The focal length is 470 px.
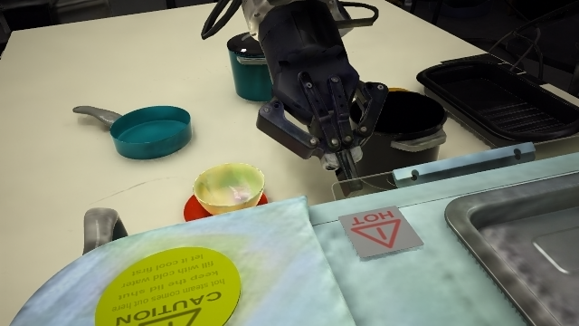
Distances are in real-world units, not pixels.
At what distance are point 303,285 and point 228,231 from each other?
4.8 cm

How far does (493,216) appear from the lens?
0.23 metres

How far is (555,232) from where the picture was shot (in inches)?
8.94

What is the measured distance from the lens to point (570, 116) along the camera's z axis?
66.4cm

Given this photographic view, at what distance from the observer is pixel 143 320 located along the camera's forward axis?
0.587 feet

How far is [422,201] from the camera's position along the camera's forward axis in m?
0.24

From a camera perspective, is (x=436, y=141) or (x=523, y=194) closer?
(x=523, y=194)

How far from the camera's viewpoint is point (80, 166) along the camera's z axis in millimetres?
651

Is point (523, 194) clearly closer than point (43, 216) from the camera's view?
Yes

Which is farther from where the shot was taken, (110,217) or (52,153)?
(52,153)

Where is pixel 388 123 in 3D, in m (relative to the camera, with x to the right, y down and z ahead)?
(0.132, -0.053, 0.634)

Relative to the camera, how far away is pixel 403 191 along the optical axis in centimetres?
24.9

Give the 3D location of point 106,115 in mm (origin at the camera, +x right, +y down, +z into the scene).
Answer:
(-278, -72, 720)

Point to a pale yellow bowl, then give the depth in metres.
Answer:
(226,178), 0.576 metres

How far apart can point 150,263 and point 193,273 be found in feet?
0.07

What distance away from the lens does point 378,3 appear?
121.6cm

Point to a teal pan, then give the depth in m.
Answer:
(170, 129), 0.719 m

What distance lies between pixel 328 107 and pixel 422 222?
0.698ft

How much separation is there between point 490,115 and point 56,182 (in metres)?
0.62
